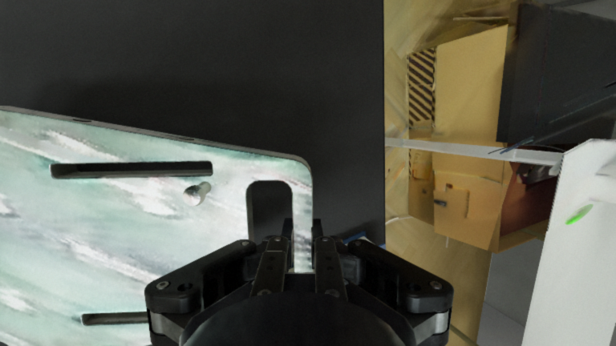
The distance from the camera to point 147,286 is 115 millimetres.
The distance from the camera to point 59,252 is 184 millimetres.
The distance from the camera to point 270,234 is 310 millimetres.
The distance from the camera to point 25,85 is 206 millimetres.
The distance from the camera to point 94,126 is 168 millimetres.
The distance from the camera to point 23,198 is 175 millimetres.
